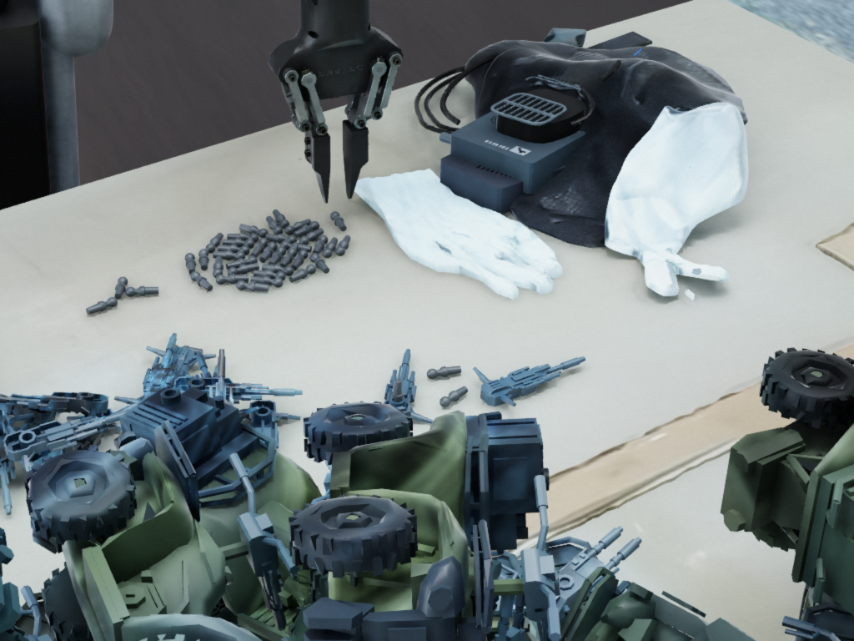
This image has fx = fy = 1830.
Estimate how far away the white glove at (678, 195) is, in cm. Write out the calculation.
True size ≈ 8.9 cm
Edge pixels: (614, 183), (731, 206)
Size in the image = √((731 − 614)² + (206 − 183)²) = 119 px
Distance = focal length × true size ÷ size in the image = 1830 × 8.9 ÷ 119 = 136.9 cm
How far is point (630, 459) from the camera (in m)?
1.13
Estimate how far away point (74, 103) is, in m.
1.47
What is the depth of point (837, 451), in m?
0.74
